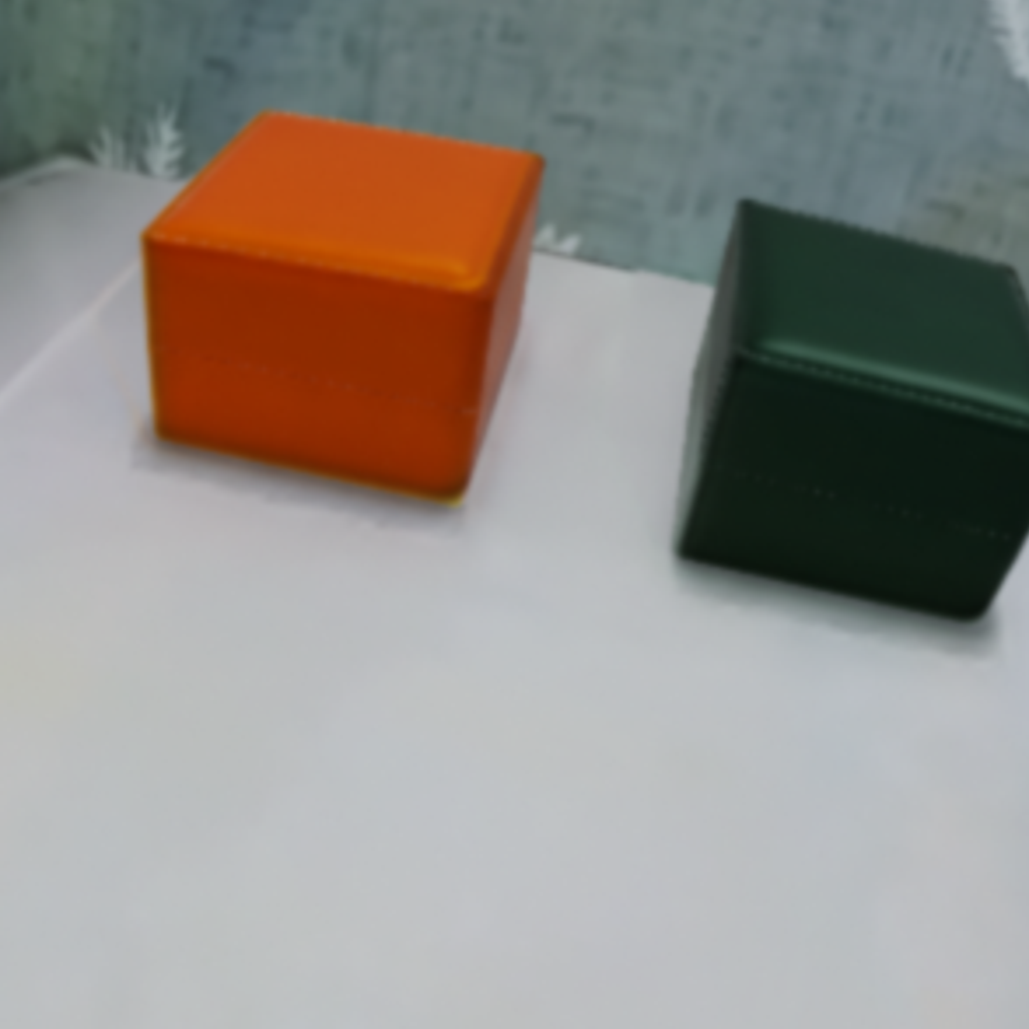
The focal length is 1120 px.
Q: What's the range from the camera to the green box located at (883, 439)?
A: 11.2 inches
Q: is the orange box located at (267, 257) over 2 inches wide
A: yes
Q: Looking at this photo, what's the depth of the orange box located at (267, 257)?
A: 11.9 inches
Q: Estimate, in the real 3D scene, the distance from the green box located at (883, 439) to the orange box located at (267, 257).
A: 6.9 inches
